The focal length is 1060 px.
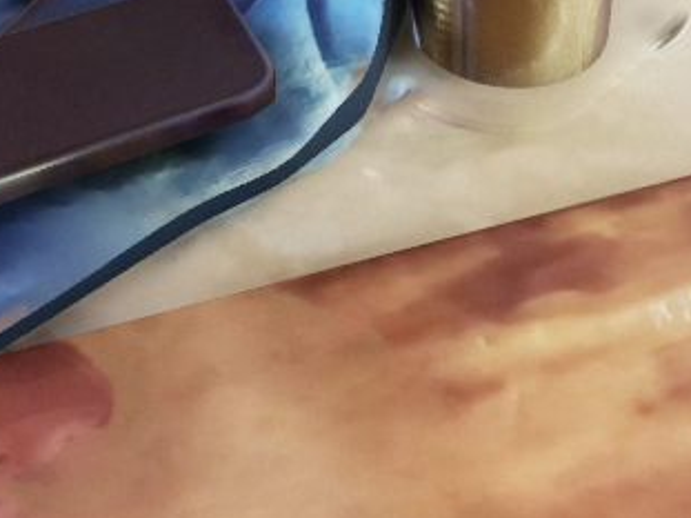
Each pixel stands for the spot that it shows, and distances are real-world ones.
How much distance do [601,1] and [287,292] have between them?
0.551 ft

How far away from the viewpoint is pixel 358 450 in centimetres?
26.9

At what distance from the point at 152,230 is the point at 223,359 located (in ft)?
0.206

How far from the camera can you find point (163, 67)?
1.135ft

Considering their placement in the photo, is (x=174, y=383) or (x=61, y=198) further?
(x=61, y=198)

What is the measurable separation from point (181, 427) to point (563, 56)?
198 mm

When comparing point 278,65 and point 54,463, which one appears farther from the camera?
point 278,65

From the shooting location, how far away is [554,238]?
1.019ft

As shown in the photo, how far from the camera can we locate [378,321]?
0.294 metres

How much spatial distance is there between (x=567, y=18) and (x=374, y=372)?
0.160 meters

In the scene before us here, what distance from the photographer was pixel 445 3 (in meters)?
0.369

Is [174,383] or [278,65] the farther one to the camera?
[278,65]

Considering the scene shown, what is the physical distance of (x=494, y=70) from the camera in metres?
0.382

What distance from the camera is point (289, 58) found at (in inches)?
14.00

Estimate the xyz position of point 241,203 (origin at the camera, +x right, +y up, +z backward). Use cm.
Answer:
(-3.4, 1.9, -35.3)

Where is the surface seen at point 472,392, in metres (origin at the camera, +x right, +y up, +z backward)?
(0.033, -0.035, -0.279)

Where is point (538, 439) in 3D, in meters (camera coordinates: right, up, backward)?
(0.049, -0.045, -0.270)

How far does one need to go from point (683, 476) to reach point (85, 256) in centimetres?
18.3

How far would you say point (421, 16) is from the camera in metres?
0.387

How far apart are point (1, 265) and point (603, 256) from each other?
0.180 meters

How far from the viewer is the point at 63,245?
0.331 metres
